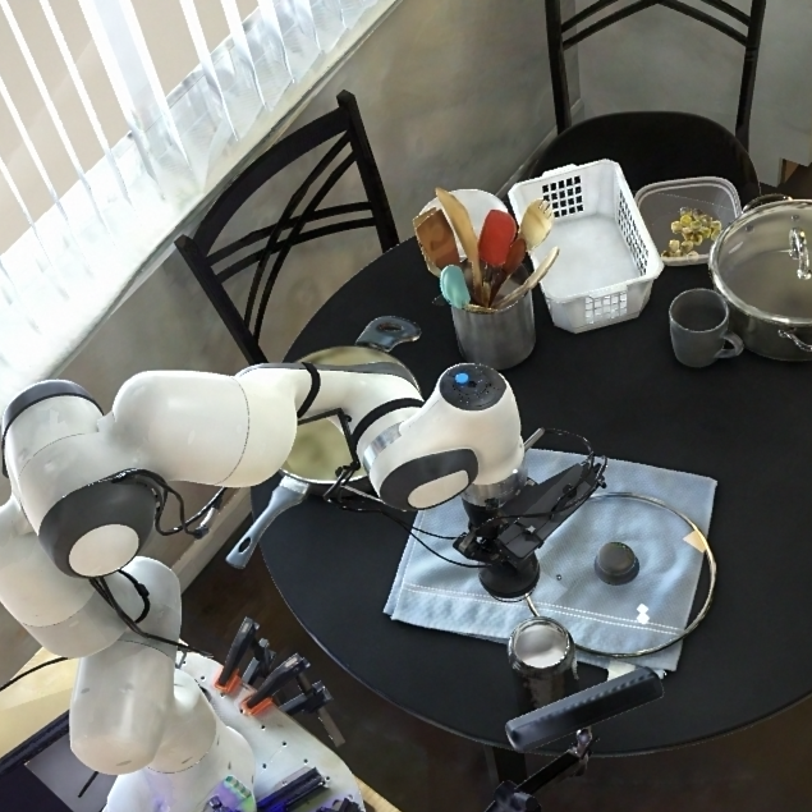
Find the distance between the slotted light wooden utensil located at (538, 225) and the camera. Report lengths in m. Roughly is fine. 2.2 m.
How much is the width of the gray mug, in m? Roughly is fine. 0.1 m.
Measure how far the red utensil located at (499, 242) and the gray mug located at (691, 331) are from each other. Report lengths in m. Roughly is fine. 0.3 m.
